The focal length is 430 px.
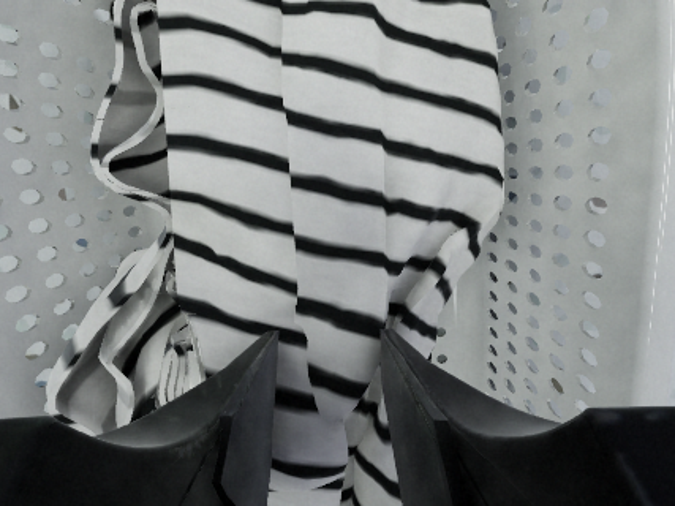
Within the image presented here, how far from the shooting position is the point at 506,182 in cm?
19.5

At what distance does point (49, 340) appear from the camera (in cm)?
17.4

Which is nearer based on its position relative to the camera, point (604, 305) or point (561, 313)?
point (604, 305)

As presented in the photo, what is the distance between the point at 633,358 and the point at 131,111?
0.663ft

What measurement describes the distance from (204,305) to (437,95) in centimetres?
10.7

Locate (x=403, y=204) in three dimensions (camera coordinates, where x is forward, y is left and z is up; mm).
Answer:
(150, -23, 17)

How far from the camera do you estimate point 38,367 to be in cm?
16.9

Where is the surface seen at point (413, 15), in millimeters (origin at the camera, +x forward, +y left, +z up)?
(149, -26, 82)

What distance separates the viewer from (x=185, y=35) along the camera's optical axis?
14.0cm

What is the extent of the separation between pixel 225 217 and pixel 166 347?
62mm

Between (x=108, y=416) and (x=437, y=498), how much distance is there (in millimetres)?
140

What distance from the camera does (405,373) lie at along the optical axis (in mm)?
101

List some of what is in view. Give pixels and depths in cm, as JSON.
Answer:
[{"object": "white plastic laundry basket", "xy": [663, 124], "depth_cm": 12.1}]

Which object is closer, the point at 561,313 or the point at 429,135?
the point at 429,135

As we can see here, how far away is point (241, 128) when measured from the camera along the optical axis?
0.14 m

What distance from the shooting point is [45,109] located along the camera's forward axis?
0.734 ft

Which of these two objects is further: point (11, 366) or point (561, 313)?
point (561, 313)

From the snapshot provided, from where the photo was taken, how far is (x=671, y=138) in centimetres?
12.1
